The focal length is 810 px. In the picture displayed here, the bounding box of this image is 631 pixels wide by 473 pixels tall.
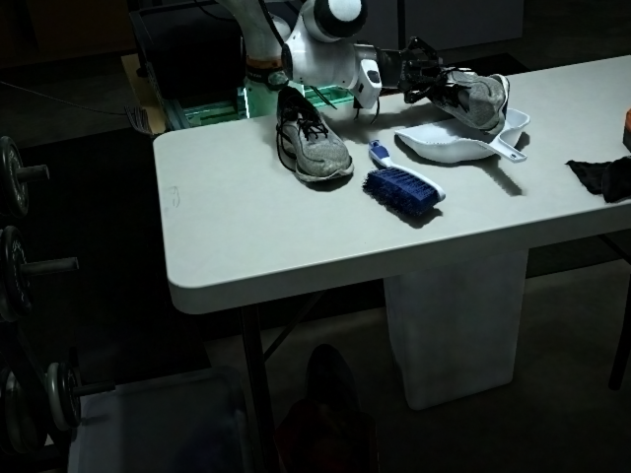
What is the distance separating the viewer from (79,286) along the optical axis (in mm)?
2822

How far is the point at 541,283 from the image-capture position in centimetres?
262.7

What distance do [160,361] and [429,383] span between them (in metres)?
0.76

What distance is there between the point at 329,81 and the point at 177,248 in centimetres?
46.0

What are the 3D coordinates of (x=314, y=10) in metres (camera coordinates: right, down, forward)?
(-0.003, -0.414, 1.476)

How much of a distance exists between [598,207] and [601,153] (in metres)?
0.20

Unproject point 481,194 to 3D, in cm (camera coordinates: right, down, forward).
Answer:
(29.3, -7.4, 142.5)

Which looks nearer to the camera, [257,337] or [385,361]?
[257,337]

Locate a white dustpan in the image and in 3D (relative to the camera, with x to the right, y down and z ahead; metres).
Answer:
[451, 143], at (0.250, -0.172, 1.490)

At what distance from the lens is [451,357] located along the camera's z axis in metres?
2.12

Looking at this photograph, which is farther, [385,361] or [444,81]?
[385,361]

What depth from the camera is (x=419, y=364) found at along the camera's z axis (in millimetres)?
2096

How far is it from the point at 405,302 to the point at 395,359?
1.143 feet

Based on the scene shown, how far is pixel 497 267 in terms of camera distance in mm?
1999

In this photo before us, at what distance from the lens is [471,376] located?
7.183 feet

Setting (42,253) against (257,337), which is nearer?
(257,337)

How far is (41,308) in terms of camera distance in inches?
107.32

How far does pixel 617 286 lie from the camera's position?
2581mm
